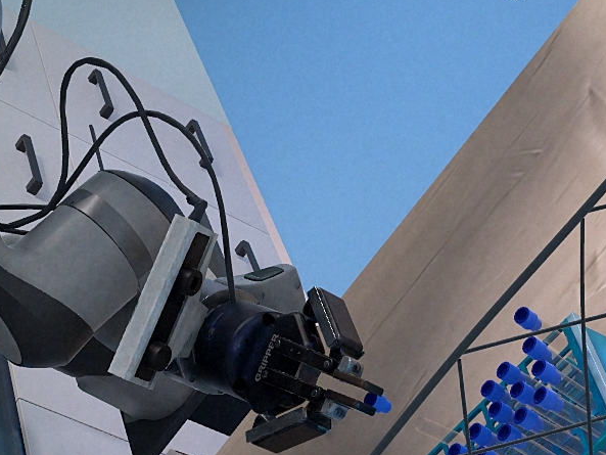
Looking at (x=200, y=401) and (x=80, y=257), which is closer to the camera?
(x=80, y=257)

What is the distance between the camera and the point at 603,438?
120.5 centimetres

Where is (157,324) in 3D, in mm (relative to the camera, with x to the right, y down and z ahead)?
(-111, 74, 1357)

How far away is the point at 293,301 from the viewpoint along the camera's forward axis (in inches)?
57.70

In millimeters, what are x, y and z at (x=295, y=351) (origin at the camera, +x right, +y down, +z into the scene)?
(-5, 93, 1339)

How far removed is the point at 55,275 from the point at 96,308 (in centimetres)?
4.4

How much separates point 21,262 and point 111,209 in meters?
0.084

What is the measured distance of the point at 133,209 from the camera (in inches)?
56.03

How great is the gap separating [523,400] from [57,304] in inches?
15.21

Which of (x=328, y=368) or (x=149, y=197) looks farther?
(x=149, y=197)

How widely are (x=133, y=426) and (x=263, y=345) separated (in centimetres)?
50.7

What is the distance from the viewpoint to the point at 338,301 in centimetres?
136.0

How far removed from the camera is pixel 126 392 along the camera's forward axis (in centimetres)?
178.4

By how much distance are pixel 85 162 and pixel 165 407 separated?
0.416 meters

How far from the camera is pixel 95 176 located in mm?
1453

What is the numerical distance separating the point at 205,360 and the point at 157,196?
145 mm

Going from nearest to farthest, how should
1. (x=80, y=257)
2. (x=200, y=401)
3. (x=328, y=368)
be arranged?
(x=328, y=368), (x=80, y=257), (x=200, y=401)

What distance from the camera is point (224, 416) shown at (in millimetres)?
1880

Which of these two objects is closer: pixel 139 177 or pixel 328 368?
pixel 328 368

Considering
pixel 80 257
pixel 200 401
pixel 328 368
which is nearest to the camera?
pixel 328 368

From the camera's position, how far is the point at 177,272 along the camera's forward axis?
1357mm

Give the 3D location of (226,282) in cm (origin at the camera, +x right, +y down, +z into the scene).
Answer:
(-6.2, 4.5, 143.8)

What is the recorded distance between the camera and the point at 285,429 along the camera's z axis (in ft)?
4.332
